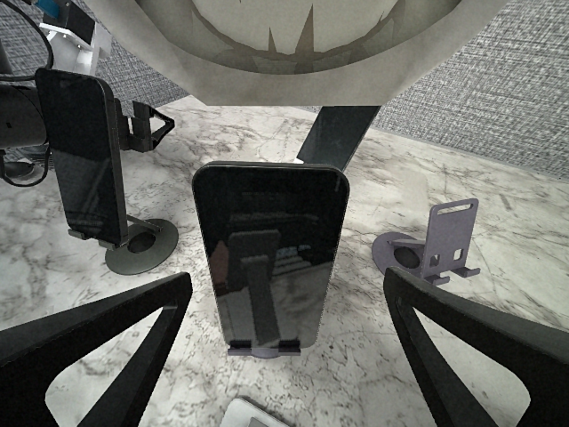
Q: Estimate the camera's range to the black phone at x=90, y=143. Answer in cm.
A: 16.1 centimetres.
Q: How far from the camera would you say the spot at x=60, y=201 is in cm?
A: 30.0 centimetres.
Q: Estimate depth: the purple round phone stand at x=448, y=230. Answer in cm.
A: 19.0 centimetres.
Q: What's the distance from my viewpoint to the spot at x=324, y=161 in cm?
A: 26.3 centimetres.
Q: Find the distance between the spot at x=364, y=284 and the camera. Answer in cm.
A: 23.5 centimetres.
Q: Not the pixel distance, the real one: how far is the black phone at x=90, y=143 from the spot at x=32, y=107 in cm?
A: 10.4 centimetres.
